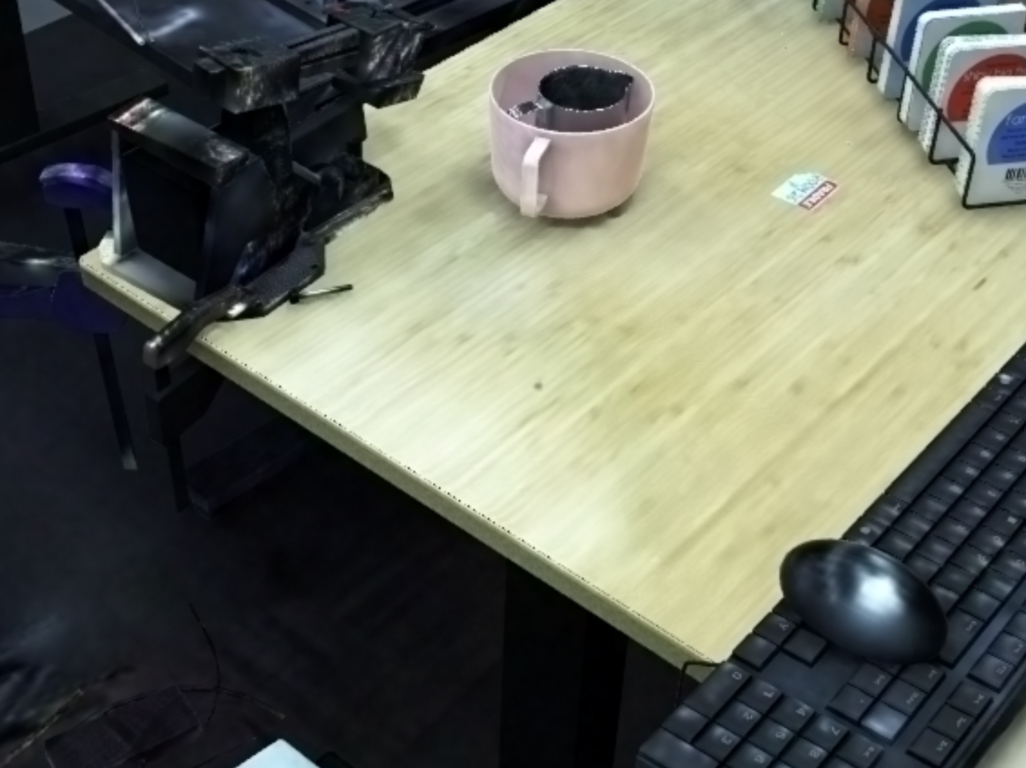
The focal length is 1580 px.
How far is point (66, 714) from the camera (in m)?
1.792
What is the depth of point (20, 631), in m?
1.881
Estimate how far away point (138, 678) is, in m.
1.833
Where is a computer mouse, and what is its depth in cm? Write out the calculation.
Position in the image: (829, 580)
Edge pixels: (783, 560), (946, 641)
Span in pixels = √((946 − 783)² + (641 − 560)²) = 182 px
Actual span ≈ 9.3 cm
Distance = focal length × actual span / span in pixels = 1580 × 9.3 / 182 = 80.7 cm
